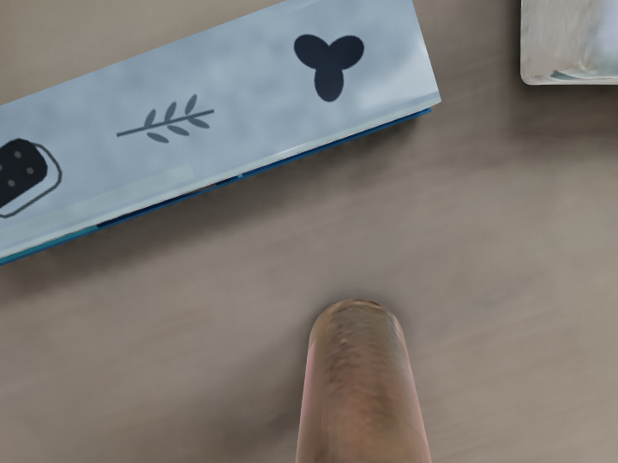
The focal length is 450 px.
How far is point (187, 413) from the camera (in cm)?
26.6
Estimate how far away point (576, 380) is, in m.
0.27
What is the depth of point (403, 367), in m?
0.19
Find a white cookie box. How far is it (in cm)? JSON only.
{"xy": [297, 67], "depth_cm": 14.1}
